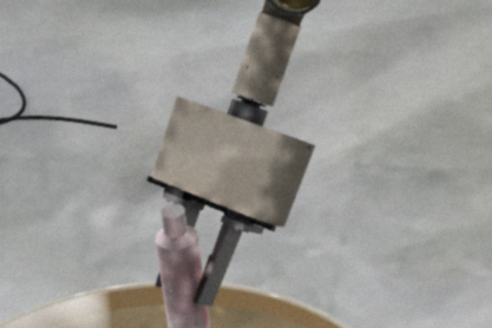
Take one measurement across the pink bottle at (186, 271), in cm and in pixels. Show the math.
Actual span ≈ 4.0 cm
Endpoints: (160, 275), (202, 269)
Span in pixels = √((202 − 160)² + (275 − 269)²) = 42 px
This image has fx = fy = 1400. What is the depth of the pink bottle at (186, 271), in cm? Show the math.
Distance = focal length × actual span / span in pixels = 1400 × 4.0 / 42 = 133.3 cm
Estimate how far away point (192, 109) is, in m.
1.330
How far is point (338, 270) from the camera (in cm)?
238.6
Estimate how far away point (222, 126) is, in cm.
131.3
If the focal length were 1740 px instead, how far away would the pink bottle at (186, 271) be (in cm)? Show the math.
Distance = focal length × actual span / span in pixels = 1740 × 4.0 / 42 = 165.7 cm
